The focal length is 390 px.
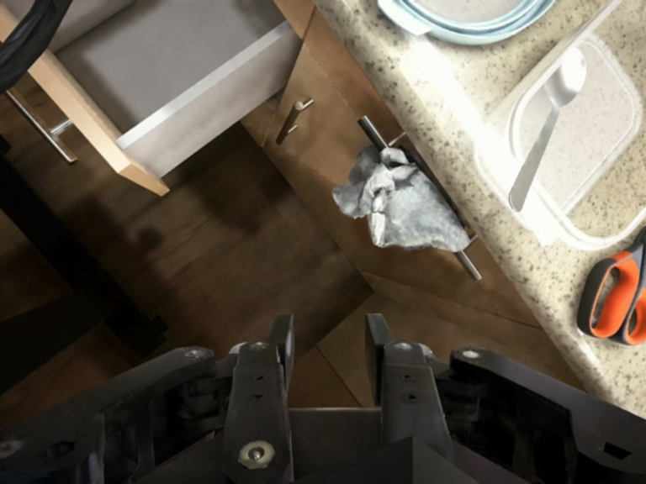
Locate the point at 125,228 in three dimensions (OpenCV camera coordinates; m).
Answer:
(-0.530, -0.037, 1.044)

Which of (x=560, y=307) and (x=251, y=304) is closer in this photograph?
(x=560, y=307)

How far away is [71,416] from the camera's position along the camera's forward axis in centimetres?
8.1

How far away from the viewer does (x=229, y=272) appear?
1.109 meters

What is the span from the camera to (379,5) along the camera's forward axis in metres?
0.275

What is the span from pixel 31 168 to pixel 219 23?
0.687m

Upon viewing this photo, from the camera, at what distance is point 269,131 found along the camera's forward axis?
2.724 ft

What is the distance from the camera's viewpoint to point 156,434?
0.105 metres

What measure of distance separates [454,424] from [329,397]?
72.8 cm

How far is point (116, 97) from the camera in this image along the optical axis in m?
0.616

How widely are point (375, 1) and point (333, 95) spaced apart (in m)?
0.185

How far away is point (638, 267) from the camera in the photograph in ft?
1.103

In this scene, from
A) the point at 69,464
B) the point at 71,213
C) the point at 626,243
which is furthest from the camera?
the point at 71,213

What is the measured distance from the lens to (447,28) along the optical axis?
0.294 metres

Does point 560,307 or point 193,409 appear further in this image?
point 560,307

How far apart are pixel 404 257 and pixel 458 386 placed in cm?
57.8

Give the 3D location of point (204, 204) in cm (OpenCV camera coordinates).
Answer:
(-33.1, -10.5, 108.8)
